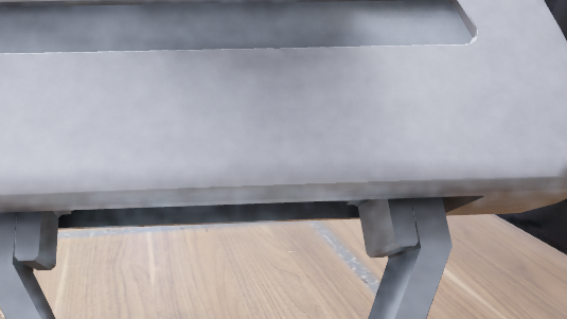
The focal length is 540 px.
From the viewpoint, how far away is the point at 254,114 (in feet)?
0.433

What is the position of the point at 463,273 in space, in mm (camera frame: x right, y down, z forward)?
(204, 132, 690)

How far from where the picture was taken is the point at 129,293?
59.4cm

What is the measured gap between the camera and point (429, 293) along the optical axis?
13.6 cm

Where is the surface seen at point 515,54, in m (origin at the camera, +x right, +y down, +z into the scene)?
(0.060, -0.028, 0.152)

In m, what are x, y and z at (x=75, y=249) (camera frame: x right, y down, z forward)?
(-0.275, 0.120, 0.685)

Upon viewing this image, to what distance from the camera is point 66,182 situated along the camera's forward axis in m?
0.118

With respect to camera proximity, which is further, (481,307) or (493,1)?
(481,307)

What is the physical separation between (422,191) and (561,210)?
2.433ft

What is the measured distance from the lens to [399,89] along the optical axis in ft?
0.466

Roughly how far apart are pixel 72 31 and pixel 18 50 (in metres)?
0.015

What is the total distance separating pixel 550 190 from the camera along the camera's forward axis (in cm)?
14.6

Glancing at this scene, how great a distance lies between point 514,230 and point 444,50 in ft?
2.416

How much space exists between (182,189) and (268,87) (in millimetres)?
34

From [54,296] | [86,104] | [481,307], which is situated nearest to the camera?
[86,104]

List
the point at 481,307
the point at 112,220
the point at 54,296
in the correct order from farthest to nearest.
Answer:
the point at 481,307
the point at 54,296
the point at 112,220

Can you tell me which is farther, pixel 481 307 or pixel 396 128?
pixel 481 307

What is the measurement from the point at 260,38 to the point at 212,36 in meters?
0.013

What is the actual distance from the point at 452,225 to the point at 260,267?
1.018ft

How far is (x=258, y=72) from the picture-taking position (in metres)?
0.136

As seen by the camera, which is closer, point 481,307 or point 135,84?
point 135,84

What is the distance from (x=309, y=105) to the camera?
136 mm

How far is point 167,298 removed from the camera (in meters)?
0.590
